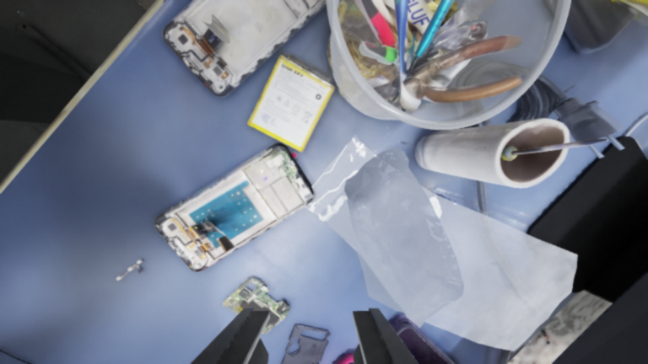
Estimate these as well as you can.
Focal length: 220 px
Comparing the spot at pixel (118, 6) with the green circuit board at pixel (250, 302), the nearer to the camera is the green circuit board at pixel (250, 302).
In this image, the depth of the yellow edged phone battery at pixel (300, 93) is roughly twenty-one centimetres.
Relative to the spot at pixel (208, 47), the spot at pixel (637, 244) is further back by ten centimetres.
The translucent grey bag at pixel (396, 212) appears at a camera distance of twenty-one centimetres.
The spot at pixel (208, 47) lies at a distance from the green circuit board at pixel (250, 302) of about twenty-six centimetres.
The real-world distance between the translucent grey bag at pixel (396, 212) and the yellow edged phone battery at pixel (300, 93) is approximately fifteen centimetres.
